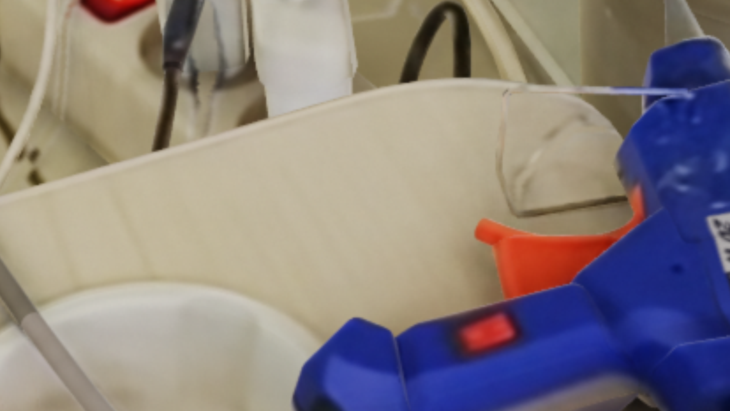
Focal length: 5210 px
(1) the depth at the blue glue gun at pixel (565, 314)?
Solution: 97.7 cm
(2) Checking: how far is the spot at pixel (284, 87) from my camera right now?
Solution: 133.1 cm
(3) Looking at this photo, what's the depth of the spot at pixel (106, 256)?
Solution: 102.9 cm
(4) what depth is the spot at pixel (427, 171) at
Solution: 104.3 cm
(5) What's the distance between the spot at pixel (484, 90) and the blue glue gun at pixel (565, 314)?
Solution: 9.6 cm
